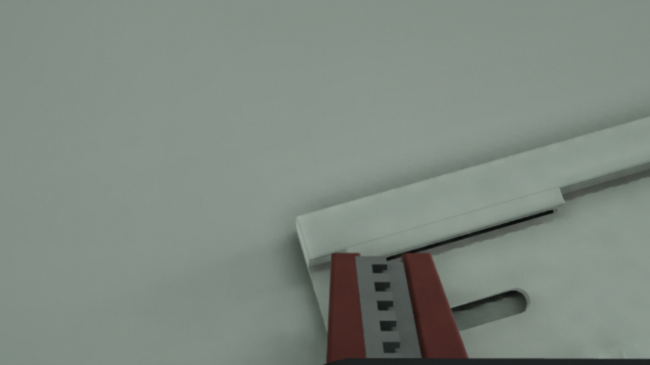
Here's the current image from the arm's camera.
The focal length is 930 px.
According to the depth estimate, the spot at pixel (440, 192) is 13.6 cm from the camera.
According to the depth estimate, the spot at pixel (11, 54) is 14.9 cm from the camera.
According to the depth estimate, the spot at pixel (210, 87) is 14.8 cm from the camera.
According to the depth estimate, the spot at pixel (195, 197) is 14.3 cm from the camera.
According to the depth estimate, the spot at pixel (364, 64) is 15.0 cm from the camera.
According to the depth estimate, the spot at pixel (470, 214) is 13.5 cm from the camera.
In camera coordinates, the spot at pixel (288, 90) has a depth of 14.8 cm.
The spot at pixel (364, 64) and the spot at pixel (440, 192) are 2.7 cm apart.
